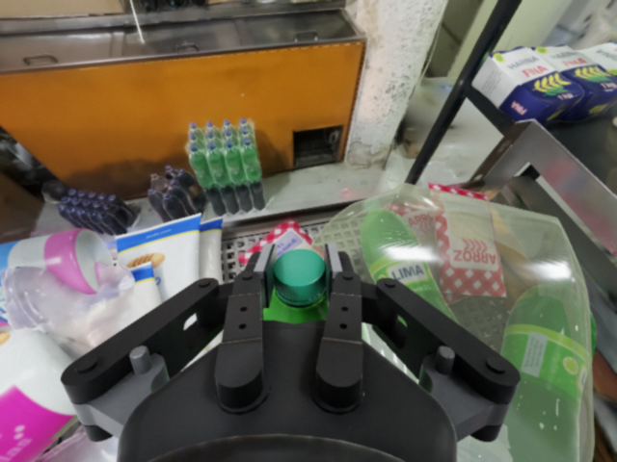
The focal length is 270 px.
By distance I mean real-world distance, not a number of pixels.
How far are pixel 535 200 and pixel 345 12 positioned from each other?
132.5 centimetres

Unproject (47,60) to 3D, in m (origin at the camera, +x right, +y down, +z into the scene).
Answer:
(-1.078, -0.707, 1.098)

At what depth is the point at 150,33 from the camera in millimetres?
1252

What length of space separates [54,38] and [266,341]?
177.4cm

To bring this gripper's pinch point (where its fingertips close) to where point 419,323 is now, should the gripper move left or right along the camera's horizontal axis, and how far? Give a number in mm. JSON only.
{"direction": "right", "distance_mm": 45}

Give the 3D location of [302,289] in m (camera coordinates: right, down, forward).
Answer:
(-0.003, 0.031, 0.143)

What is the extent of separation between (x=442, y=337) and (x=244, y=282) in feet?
0.267

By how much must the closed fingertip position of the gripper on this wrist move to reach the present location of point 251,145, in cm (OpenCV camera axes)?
(-27.7, -43.9, 114.3)

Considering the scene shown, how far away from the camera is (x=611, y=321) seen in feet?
2.545

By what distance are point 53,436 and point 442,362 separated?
375 mm

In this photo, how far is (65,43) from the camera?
1.155 m

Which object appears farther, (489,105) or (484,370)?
(489,105)

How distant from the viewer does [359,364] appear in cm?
7.0

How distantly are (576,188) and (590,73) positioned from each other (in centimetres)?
27.4

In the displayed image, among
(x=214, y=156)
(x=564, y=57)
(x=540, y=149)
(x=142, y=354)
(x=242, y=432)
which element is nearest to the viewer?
(x=242, y=432)

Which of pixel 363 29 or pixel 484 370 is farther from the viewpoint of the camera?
pixel 363 29

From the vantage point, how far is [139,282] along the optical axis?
36.3cm

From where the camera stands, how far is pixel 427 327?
9.4 cm

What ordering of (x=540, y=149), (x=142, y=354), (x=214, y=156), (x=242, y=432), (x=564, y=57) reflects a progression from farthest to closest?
1. (x=214, y=156)
2. (x=564, y=57)
3. (x=540, y=149)
4. (x=142, y=354)
5. (x=242, y=432)

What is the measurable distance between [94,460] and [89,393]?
31.6cm

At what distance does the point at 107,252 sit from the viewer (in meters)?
0.374

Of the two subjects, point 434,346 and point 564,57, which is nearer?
point 434,346

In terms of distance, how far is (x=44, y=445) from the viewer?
0.256 m

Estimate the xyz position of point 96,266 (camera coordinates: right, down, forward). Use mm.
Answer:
(-270, 45, 339)

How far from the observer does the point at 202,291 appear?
0.114m

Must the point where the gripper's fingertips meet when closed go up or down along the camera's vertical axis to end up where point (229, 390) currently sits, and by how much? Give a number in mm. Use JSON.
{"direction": "down", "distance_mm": 19}

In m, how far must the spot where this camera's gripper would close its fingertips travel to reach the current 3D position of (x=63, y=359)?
0.281
